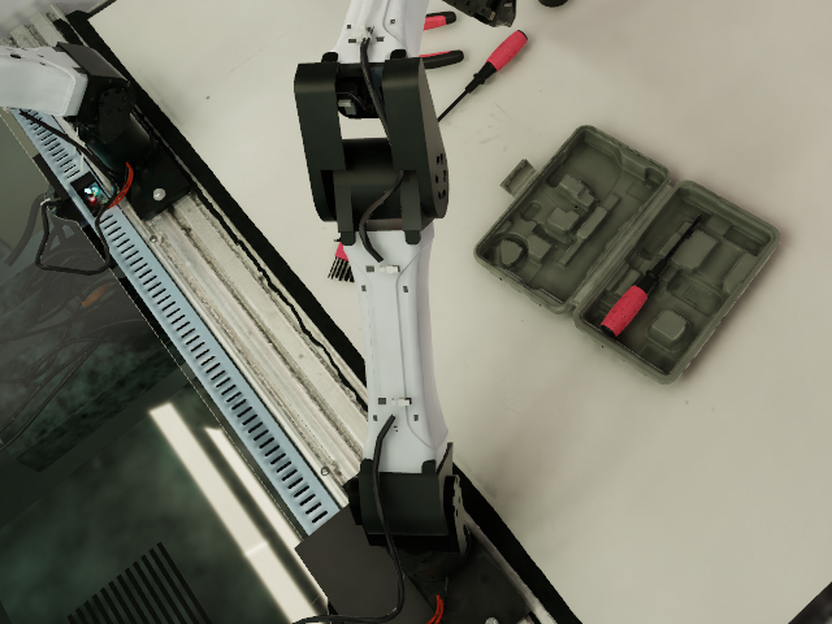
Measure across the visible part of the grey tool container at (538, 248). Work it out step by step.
True size ≈ 27.0 cm
Opposite edges: (512, 170), (727, 313)
Size in the image = √((727 − 512)² + (313 − 170)²) = 258 px
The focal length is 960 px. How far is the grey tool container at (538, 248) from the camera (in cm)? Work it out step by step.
Depth = focal length × true size / size in the image = 960 × 27.0 / 258 = 100.5 cm
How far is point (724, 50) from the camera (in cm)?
109.9
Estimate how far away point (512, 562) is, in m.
0.873
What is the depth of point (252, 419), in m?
0.994
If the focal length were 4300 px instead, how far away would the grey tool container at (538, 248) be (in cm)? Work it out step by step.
Depth = focal length × true size / size in the image = 4300 × 27.0 / 258 = 450.0 cm
